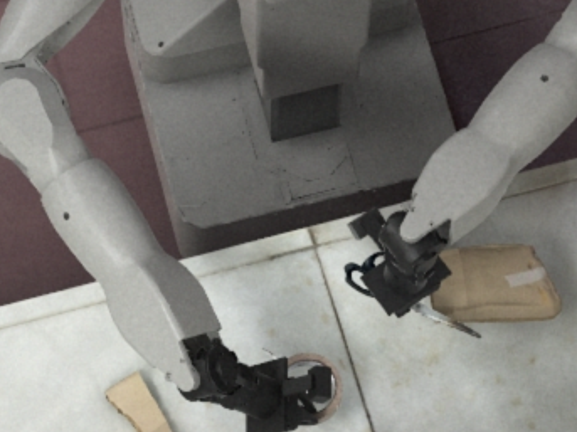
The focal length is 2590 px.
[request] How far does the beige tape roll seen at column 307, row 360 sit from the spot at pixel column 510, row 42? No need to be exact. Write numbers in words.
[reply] one hundred forty-three centimetres
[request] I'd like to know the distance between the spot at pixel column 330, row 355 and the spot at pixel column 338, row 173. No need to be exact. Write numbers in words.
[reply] eighty-six centimetres
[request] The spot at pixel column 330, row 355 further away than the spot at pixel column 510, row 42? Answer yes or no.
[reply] no
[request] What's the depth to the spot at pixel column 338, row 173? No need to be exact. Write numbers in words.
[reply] four hundred thirty-nine centimetres
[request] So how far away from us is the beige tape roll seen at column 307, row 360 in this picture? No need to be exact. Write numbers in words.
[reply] three hundred forty-nine centimetres
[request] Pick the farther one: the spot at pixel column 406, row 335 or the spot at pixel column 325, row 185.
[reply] the spot at pixel column 325, row 185
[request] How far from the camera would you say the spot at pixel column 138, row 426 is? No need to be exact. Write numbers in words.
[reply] three hundred fifty-two centimetres
